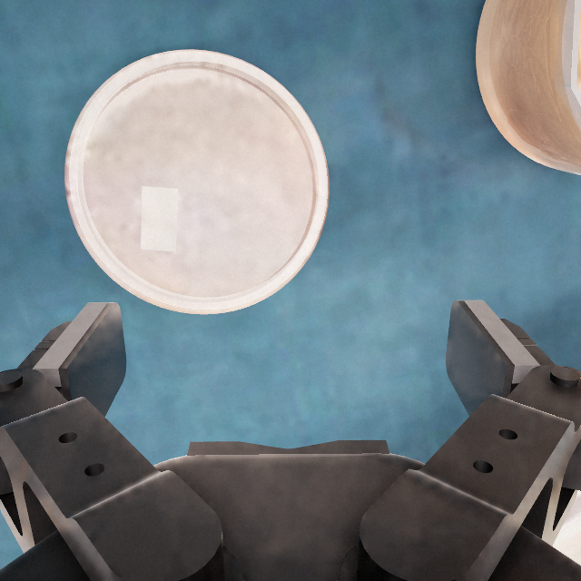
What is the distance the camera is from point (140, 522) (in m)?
0.06

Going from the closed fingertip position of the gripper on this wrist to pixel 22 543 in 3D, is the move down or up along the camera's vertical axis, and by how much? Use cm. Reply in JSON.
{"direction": "down", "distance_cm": 3.3}

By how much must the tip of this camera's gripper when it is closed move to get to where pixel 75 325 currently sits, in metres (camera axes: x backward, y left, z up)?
(0.026, 0.047, 0.002)

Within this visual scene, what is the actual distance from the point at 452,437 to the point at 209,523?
0.120 feet

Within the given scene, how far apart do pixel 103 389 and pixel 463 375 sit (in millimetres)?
86

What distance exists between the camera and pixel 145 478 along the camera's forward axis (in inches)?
2.76

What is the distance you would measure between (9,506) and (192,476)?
4.3 centimetres

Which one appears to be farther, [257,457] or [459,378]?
[459,378]

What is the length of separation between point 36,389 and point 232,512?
47 mm

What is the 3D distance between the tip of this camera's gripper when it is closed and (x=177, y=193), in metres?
0.06

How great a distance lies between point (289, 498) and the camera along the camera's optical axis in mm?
76

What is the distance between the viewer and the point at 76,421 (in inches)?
3.23

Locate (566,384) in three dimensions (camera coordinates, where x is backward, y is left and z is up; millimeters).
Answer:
(-100, -49, -17)

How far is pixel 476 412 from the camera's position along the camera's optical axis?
0.276ft

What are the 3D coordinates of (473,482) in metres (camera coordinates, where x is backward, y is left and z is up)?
(-0.070, -0.023, -0.024)

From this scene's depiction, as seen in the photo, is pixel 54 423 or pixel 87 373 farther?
pixel 87 373

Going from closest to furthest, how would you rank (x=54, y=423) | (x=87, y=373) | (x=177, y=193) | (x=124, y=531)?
(x=124, y=531), (x=54, y=423), (x=87, y=373), (x=177, y=193)

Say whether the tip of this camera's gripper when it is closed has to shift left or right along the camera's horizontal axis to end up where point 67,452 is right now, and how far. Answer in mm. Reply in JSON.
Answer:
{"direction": "left", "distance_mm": 29}

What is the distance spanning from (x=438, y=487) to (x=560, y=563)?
17 millimetres

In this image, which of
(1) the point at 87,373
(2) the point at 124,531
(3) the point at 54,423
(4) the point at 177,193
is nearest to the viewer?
(2) the point at 124,531

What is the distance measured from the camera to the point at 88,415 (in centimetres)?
8.4

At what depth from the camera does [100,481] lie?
70mm

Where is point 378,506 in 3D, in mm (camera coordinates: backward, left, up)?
(-63, -10, -24)

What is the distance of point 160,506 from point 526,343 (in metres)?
0.10

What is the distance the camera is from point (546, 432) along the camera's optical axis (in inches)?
3.13

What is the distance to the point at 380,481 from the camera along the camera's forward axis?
0.258 feet
